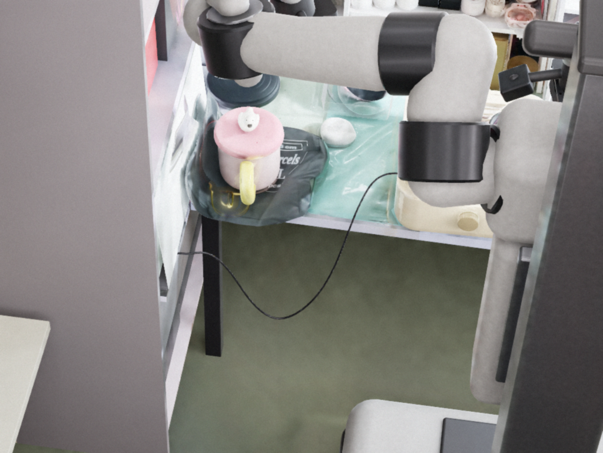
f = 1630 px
Prompt: Not the pixel distance, the real one: how far is the surface at <221, 51> from the surface at <188, 284>? Use a full sentence.
Response: distance from the surface at <221, 51> to the surface at <188, 284> is roughly 0.96m

Prompt: Need the camera-distance difference: the surface at <188, 284> minus the surface at <221, 51>. Use a full sentence.
Response: The distance from the camera to the surface at <188, 284> minus the distance to the surface at <221, 51> comes out to 0.91m.

Prompt: Which is nearer to us in this shot, the surface at <284, 176> or the surface at <375, 86>? Use a full sentence.
Response: In this photo, of the surface at <284, 176> and the surface at <375, 86>, the one closer to the camera is the surface at <375, 86>.

Prompt: Which is closer to where the photo was taken from, the surface at <271, 81> or the surface at <497, 123>? Use a full sentence.
Response: When the surface at <271, 81> and the surface at <497, 123> are compared by distance to the camera, the closer is the surface at <497, 123>.

